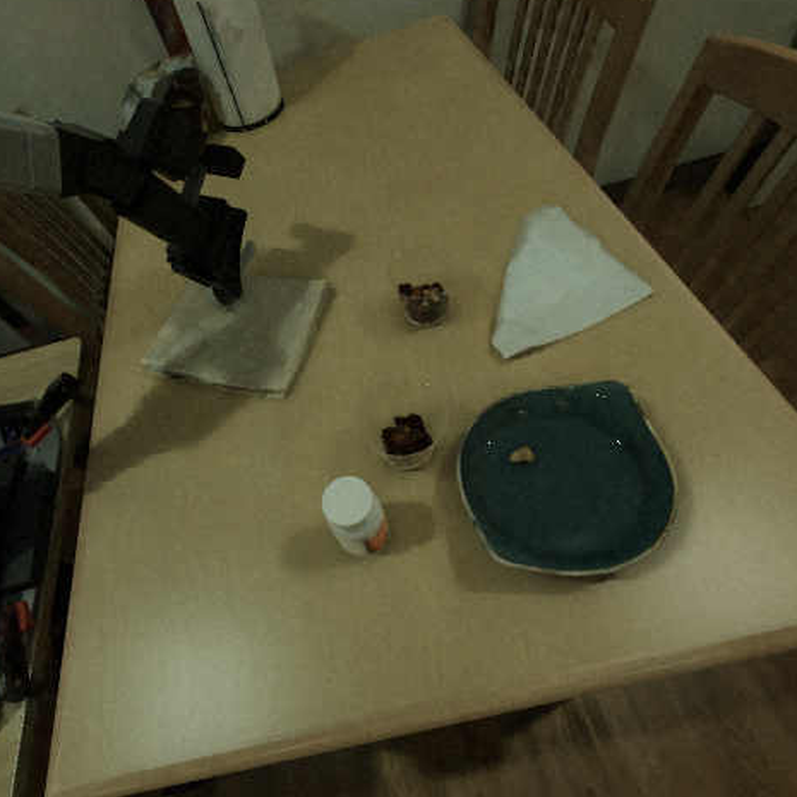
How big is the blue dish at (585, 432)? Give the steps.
Real size ≈ 18.5 cm
Endpoints: (461, 496), (673, 465)
Size in pixels = √((673 - 461)² + (496 - 465)²) = 214 px
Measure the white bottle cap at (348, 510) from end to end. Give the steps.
Real size ≈ 4.6 cm
Endpoints: (348, 476), (348, 531)
Size in pixels = 531 - 476 = 55 px
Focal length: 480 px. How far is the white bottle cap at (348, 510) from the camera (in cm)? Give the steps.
Distance = focal length × real size / size in pixels = 480 × 4.6 / 55 = 40.1 cm
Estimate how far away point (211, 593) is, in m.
0.475
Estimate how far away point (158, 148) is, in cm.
48.6
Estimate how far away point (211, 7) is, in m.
0.793
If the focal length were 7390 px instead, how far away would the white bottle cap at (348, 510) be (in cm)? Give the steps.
Distance = focal length × real size / size in pixels = 7390 × 4.6 / 55 = 618.1 cm
